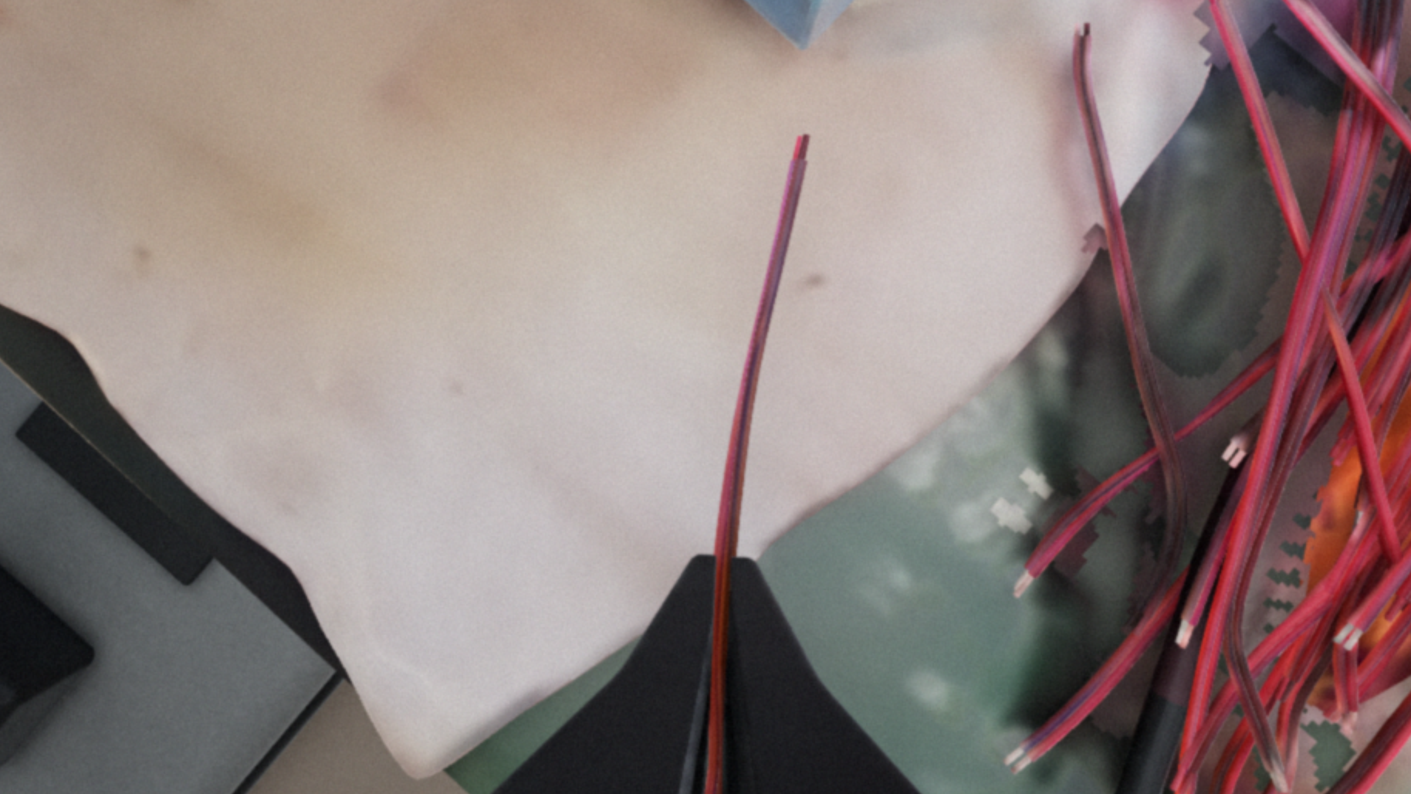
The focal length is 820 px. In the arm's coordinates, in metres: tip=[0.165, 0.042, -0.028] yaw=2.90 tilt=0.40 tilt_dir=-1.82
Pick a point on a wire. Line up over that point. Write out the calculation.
Wire: at (1235, 638)
Where the gripper would land: (723, 515)
Offset right in the picture ≈ 0.090 m
Offset up in the picture ≈ -0.015 m
Picture right, in the arm's axes = (cos(yaw), sin(yaw)) = (cos(2.90), sin(2.90)) = (-0.971, 0.239)
Picture up, in the arm's axes = (-sin(yaw), cos(yaw)) = (-0.239, -0.971)
Move = offset right * picture right + offset up * picture up = 0.090 * (-0.971, 0.239) + (-0.015) * (-0.239, -0.971) = (-0.084, 0.036) m
Goal = tip + move = (0.165, 0.042) + (-0.084, 0.036) = (0.081, 0.078) m
Length of the move = sqrt((-0.084)^2 + 0.036^2) = 0.091 m
Lined up before the move (within 0.02 m)? 0.091 >= 0.02, so no
